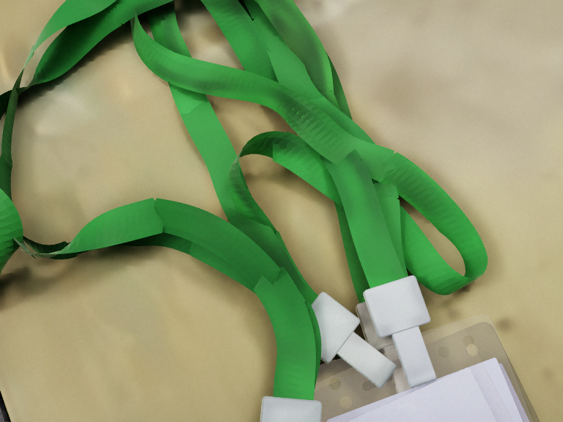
the depth at point [324, 37]? I'd estimate 0.288 metres.
How far back from the lens is point [407, 137]? Looks like 0.271 metres.
Can you tell how far point [311, 139] is from the camera? I'd say 0.255 metres.
Depth to point [227, 285], please. Around 0.254 metres.
Please estimate how far point [484, 40] lies from point [407, 137]. I get 0.062 metres.
Estimate depth: point [16, 82]. It's 0.270 metres away.
Find the real distance, not the image one, between point [311, 139] and point [227, 285]. Somewhere around 0.070 metres.
Camera-to-point [117, 16] range? I'd estimate 0.281 metres.
